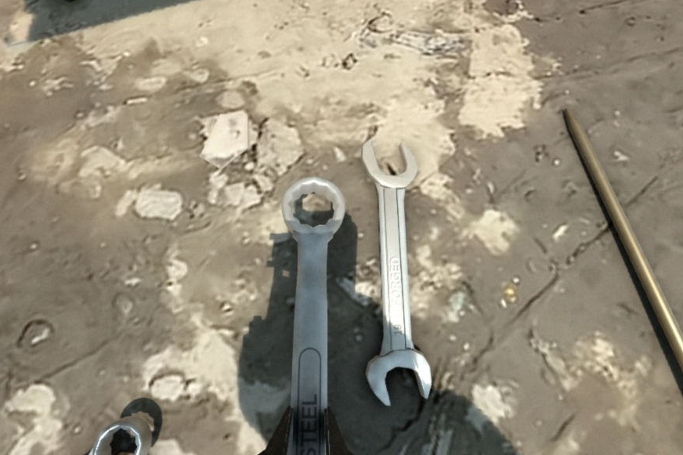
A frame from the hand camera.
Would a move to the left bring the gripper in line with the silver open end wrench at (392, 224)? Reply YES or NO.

NO

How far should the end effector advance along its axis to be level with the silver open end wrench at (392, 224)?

about 76 millimetres

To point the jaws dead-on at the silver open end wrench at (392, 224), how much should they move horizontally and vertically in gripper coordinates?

right: 53 millimetres, then up: 71 millimetres

